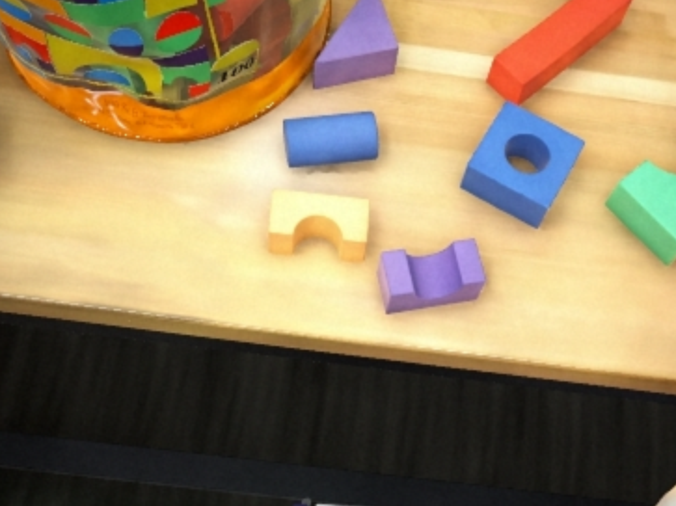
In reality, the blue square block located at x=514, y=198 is 8 centimeters wide.
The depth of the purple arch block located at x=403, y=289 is 72 centimeters.
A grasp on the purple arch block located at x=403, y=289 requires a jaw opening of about 4 centimeters.
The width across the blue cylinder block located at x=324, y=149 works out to 4 centimeters.
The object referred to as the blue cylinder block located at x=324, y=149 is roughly 8 centimeters long.
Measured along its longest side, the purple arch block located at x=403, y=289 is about 8 centimeters.
